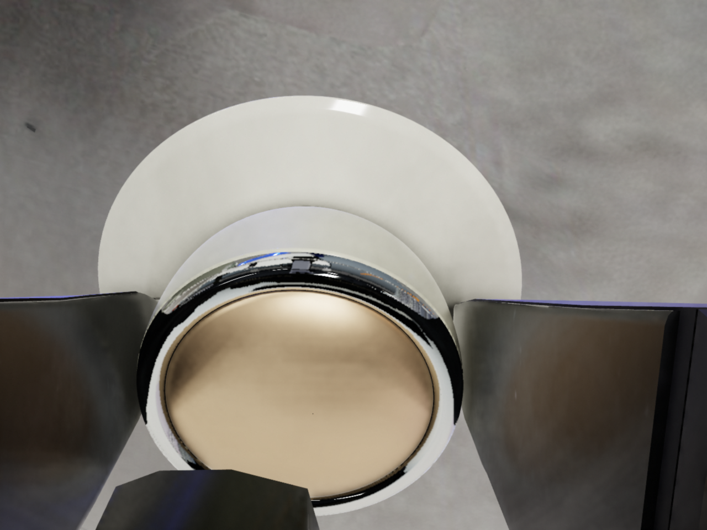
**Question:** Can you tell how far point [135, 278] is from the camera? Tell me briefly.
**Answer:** In this image, the depth of point [135, 278] is roughly 13.0cm.

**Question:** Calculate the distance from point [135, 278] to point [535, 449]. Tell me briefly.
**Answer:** Point [135, 278] and point [535, 449] sit about 7.2cm from each other.

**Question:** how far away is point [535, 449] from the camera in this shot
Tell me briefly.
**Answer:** From the lens, point [535, 449] is about 8.8cm away.

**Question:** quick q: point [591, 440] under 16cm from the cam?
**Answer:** Yes.

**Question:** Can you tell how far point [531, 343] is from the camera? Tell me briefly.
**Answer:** The distance from the camera to point [531, 343] is 8.8cm.

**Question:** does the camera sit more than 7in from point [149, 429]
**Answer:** No.

